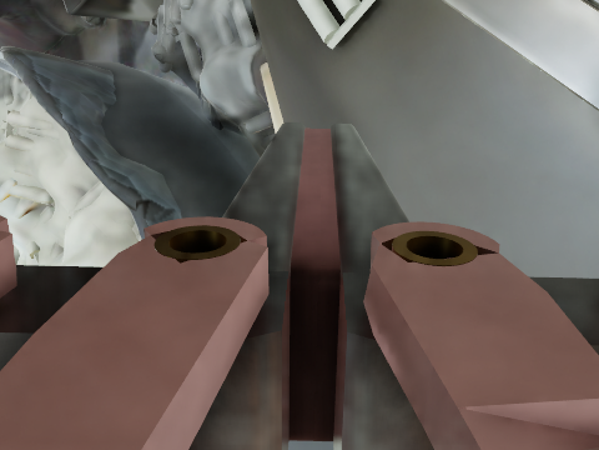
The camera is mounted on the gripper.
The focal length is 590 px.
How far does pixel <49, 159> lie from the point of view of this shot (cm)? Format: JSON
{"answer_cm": 32.0}
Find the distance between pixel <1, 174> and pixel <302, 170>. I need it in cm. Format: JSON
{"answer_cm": 30.0}
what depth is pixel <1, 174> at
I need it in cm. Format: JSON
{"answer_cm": 33.0}
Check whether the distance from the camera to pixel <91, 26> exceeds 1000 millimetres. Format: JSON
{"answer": false}
